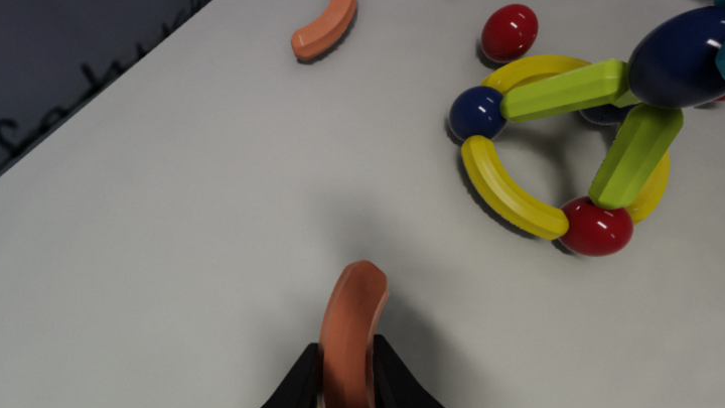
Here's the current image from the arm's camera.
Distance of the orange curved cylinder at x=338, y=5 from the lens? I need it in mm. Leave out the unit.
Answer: 199
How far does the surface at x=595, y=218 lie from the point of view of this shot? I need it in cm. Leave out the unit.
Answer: 15.4
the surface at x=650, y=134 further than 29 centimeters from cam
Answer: No
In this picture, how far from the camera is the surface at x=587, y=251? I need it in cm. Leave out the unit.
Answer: 16.0
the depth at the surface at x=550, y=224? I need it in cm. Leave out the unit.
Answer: 15.9
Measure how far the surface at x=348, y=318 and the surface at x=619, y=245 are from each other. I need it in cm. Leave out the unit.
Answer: 15.1
